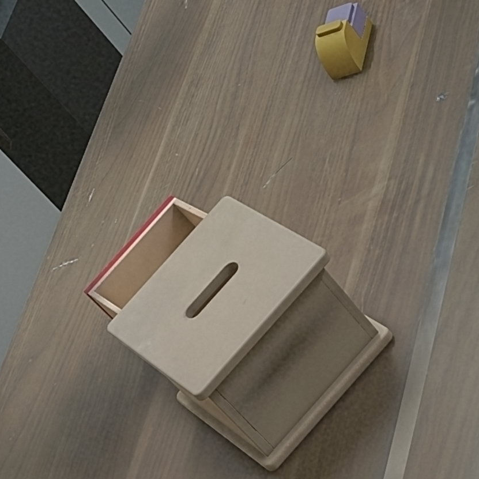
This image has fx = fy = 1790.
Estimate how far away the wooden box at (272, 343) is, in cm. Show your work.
Actual size ≈ 18.3 cm
Edge pixels: (172, 253), (336, 401)
Size in the image = sqrt((336 - 172)^2 + (401 - 253)^2) = 221 px
Distance = focal length * actual size / size in the image = 1790 * 18.3 / 221 = 148.2 cm
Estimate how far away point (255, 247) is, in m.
1.41
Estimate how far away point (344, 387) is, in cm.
141.7
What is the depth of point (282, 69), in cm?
173.6
